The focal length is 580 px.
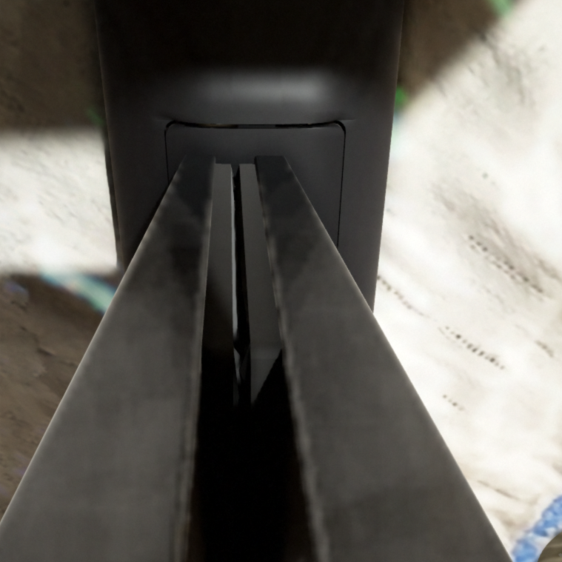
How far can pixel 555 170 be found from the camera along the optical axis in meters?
0.105

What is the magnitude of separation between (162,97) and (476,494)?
0.122 metres

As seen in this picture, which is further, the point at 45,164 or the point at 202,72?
the point at 45,164

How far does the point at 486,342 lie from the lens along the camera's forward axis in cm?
12.2

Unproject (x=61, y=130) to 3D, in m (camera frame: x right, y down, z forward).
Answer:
(-0.037, -0.025, 0.097)

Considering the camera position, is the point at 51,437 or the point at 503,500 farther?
the point at 503,500

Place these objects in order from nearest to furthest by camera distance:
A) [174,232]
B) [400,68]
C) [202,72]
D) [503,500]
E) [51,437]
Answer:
1. [51,437]
2. [174,232]
3. [202,72]
4. [400,68]
5. [503,500]

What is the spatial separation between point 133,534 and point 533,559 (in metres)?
0.163

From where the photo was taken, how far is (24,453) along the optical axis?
0.126 metres

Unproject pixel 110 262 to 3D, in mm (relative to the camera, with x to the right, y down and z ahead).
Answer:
(-32, -3, 109)

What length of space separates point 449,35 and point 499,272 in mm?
46

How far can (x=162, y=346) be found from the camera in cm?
3.4

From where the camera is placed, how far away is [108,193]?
0.335ft

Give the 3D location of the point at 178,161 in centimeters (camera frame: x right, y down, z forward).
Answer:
(-1.4, -1.6, 8.0)

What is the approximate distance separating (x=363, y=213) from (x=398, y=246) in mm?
24

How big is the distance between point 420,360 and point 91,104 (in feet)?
0.272

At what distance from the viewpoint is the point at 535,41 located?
9.3 centimetres

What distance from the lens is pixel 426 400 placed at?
5.03 inches

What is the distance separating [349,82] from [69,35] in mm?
46

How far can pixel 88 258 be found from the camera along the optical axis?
0.356 feet

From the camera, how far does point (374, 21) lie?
3.15 inches

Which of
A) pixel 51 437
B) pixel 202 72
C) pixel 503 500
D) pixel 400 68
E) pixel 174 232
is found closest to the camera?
pixel 51 437
